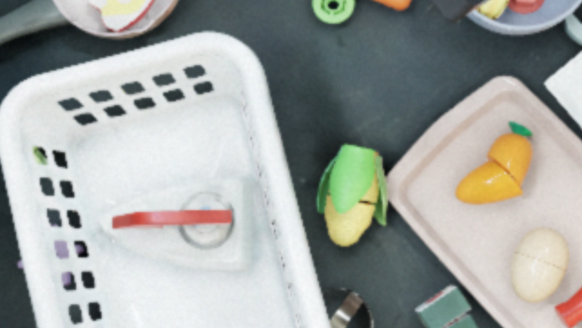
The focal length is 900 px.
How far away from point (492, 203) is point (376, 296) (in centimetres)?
12.3

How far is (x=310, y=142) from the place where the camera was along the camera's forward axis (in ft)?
2.485

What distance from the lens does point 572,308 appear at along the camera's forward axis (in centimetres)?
70.2

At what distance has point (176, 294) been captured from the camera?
0.741m

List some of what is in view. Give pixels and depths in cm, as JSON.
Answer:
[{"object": "white plastic basket", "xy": [178, 140], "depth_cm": 75.9}]

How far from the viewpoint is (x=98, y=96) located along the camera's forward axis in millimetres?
773

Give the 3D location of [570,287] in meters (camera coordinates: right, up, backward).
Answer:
(0.228, -0.100, -0.727)

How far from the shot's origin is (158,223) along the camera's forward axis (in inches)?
26.48

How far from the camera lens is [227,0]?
0.777m

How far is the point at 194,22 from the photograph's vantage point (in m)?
0.776

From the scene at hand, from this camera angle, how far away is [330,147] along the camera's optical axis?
0.756 meters

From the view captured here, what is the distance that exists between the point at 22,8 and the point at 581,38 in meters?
0.467

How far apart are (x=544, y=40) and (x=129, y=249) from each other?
0.390 metres

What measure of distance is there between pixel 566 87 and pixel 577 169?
0.069 m

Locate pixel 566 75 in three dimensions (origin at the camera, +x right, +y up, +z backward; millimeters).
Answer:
(230, 74, -744)
